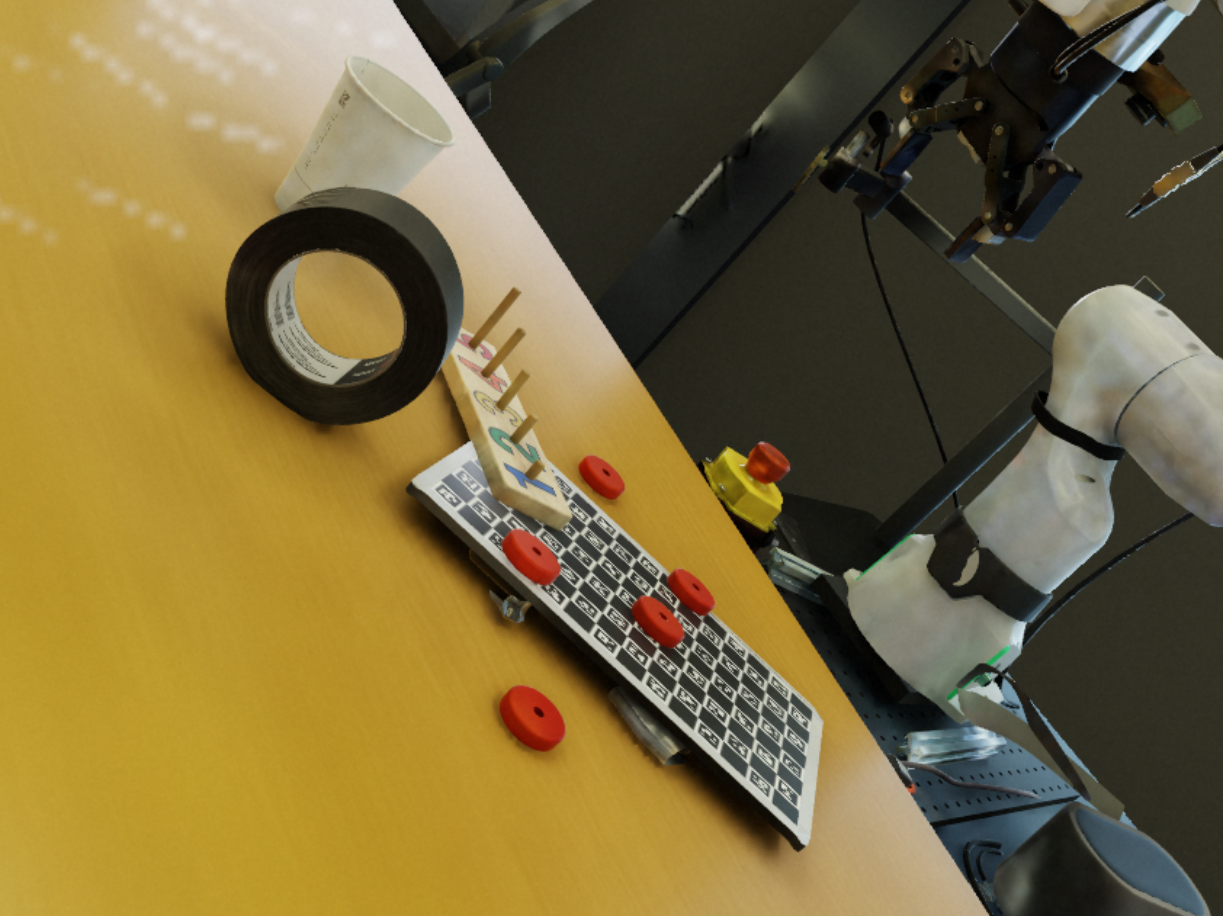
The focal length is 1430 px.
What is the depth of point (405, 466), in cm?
84.1
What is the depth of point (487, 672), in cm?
74.1
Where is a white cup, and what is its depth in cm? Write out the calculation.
Position in the image: (397, 132)
Endpoints: (313, 128), (412, 180)
Size in the image = sqrt((412 - 313)^2 + (180 - 128)^2) = 112 px
Actual size: about 7.2 cm
Depth = focal length * actual size / size in the image = 1430 * 7.2 / 112 = 91.9 cm
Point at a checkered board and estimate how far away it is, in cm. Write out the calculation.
Position in the image: (683, 683)
Endpoints: (441, 460), (813, 805)
Size in the image = sqrt((813 - 441)^2 + (805 - 460)^2) = 507 px
Actual size: about 29.9 cm
Depth = focal length * actual size / size in the image = 1430 * 29.9 / 507 = 84.3 cm
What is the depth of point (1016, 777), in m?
1.444
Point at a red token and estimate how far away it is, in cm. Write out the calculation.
Position in the image: (516, 707)
Endpoints: (506, 692), (558, 744)
Size in the image = sqrt((558 - 506)^2 + (744 - 692)^2) = 74 px
Actual size: about 3.7 cm
Depth = focal length * actual size / size in the image = 1430 * 3.7 / 74 = 71.5 cm
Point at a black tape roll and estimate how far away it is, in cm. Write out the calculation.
Position in the image: (253, 311)
Endpoints: (247, 374), (445, 239)
Size in the image = sqrt((445 - 247)^2 + (374 - 239)^2) = 240 px
Actual size: about 13.1 cm
Depth = focal length * actual size / size in the image = 1430 * 13.1 / 240 = 78.1 cm
